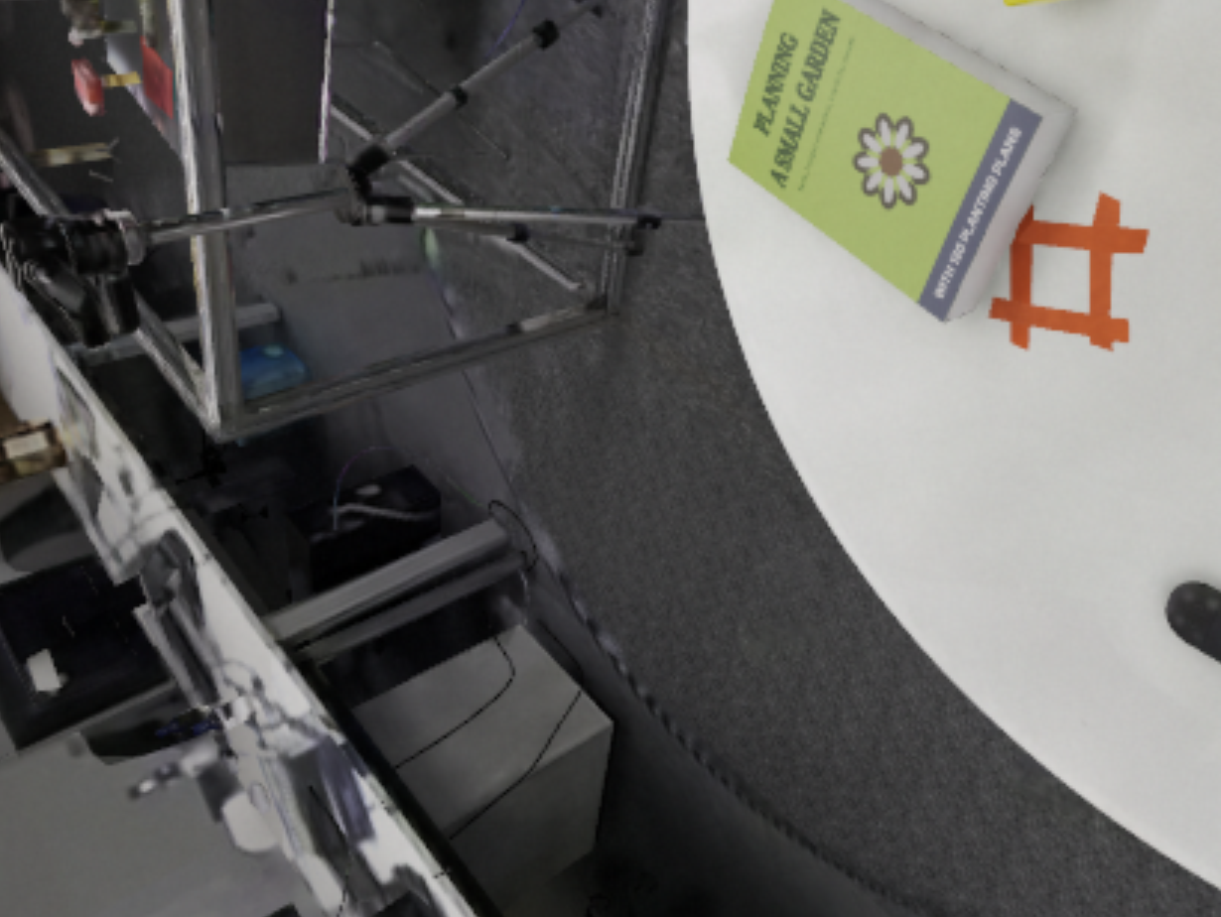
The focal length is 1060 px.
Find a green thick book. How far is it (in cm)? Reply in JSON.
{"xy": [900, 126], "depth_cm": 80.0}
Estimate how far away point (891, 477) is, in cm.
95.8
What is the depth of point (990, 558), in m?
0.900
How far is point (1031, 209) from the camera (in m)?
0.787
